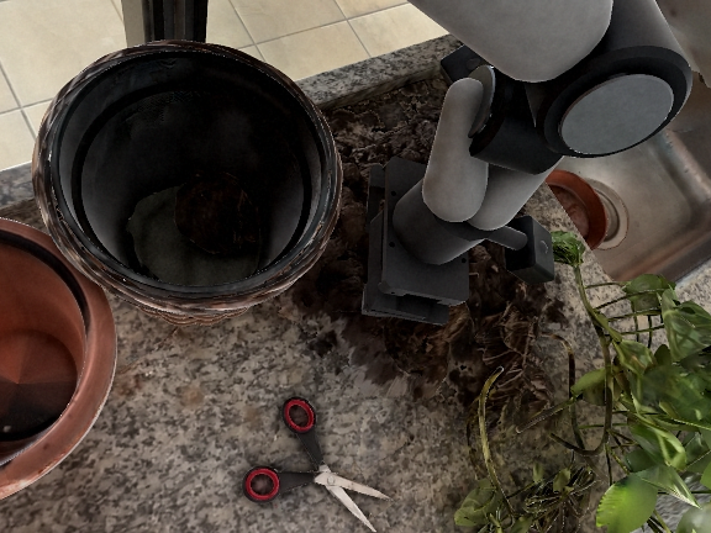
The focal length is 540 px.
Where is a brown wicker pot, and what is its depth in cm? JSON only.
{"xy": [148, 106], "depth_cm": 42.1}
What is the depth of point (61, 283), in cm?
35.1
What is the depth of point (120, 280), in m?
0.34
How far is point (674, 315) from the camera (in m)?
0.41
